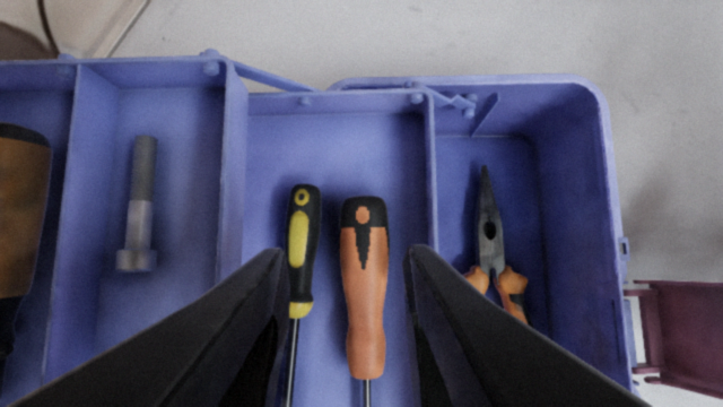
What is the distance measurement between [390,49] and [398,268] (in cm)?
17.9

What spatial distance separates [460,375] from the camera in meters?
0.05

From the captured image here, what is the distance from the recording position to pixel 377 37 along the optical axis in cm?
28.6

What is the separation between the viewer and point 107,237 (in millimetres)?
160

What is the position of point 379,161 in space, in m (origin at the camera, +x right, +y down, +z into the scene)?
(0.009, -0.022, 0.194)

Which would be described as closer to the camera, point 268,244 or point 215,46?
point 268,244

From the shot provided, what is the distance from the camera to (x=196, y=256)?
157mm

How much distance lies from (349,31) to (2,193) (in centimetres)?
23.1

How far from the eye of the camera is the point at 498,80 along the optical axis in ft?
0.66

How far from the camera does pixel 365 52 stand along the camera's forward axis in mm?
285

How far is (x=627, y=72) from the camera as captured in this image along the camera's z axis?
10.86 inches

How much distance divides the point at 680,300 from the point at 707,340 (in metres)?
0.02

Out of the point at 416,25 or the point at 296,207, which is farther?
the point at 416,25

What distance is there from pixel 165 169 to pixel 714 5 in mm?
391

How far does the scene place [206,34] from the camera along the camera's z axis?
0.29m

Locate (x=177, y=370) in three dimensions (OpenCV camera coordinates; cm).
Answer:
(-2.1, 1.9, 4.2)

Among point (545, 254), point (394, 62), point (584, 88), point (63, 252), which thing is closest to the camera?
point (63, 252)
